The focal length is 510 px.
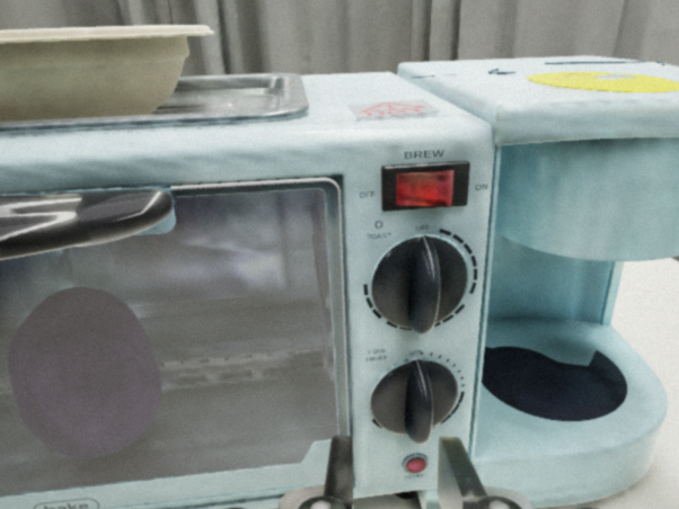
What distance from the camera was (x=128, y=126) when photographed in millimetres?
189

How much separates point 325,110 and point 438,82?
0.236 feet

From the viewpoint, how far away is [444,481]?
0.498ft

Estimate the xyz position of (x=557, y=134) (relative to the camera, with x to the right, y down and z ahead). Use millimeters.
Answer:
(76, -42, 177)

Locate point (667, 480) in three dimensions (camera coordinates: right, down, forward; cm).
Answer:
(18.1, 12.5, 27.6)

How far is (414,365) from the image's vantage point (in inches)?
8.17

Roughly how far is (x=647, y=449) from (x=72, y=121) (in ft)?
0.998

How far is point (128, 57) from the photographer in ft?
0.669

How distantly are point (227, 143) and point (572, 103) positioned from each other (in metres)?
0.117

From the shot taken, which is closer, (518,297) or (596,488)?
(596,488)

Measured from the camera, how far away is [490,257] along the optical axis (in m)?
0.197

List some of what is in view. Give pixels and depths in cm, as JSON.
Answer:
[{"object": "grey metal tray", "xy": [261, 97], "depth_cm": 30.2}]

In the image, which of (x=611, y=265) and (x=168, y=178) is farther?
(x=611, y=265)

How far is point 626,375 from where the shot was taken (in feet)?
0.958

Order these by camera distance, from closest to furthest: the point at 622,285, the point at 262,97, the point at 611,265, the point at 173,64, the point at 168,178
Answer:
the point at 168,178 < the point at 173,64 < the point at 262,97 < the point at 611,265 < the point at 622,285

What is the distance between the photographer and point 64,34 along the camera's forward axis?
17.7cm

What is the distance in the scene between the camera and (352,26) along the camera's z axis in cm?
186.8

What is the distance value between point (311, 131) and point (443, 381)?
11.4cm
